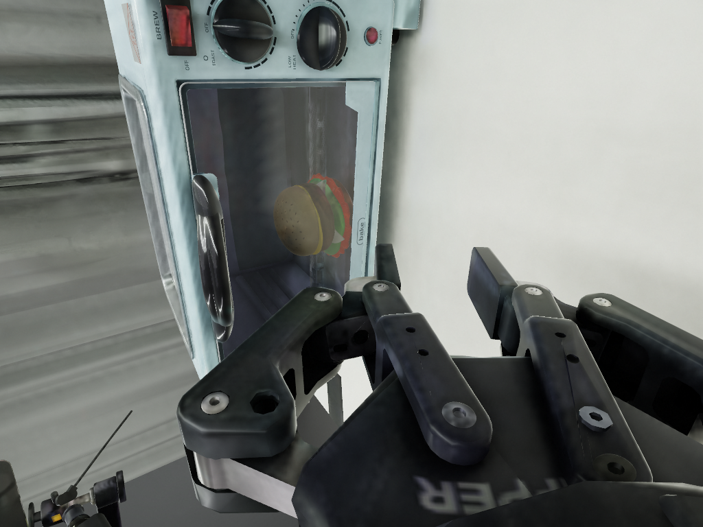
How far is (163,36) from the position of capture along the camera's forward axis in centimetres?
22.9

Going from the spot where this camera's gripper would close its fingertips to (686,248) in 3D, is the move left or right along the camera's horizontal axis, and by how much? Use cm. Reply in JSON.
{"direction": "right", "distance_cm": 13.3}

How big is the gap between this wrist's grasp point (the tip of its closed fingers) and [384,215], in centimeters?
24.9

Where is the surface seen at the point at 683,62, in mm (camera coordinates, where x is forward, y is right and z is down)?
(186, 152, -93)

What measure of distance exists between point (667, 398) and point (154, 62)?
27.9cm

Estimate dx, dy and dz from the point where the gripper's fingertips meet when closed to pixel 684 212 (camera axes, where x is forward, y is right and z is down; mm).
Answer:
(25, 130, -26)

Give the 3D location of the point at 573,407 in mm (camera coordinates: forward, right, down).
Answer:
(78, 43, 28)

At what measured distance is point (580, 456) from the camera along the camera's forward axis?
2.68 inches

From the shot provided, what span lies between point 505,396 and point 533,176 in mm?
213

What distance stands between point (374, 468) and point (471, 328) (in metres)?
0.291

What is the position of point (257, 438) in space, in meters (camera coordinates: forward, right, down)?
(0.077, -0.018, 0.033)

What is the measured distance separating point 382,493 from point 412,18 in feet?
1.085

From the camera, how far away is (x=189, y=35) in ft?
0.759

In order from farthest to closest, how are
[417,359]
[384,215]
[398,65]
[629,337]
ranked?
[384,215], [398,65], [629,337], [417,359]

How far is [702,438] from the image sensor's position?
0.089m

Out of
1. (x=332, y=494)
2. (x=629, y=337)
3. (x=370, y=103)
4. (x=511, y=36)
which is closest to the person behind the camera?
(x=332, y=494)

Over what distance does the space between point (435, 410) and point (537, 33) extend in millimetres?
251

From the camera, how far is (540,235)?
268 mm

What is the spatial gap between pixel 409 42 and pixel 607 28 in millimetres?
160

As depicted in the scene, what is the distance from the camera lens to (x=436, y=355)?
0.089m

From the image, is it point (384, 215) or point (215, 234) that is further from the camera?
point (384, 215)

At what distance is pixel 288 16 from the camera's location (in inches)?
10.19

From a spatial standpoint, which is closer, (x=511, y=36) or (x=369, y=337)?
(x=369, y=337)

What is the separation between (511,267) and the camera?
294 millimetres

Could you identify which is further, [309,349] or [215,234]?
[215,234]

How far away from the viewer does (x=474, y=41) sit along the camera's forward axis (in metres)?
0.278

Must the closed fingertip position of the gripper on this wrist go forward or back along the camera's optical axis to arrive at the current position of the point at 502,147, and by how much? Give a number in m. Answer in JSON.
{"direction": "forward", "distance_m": 0.105}
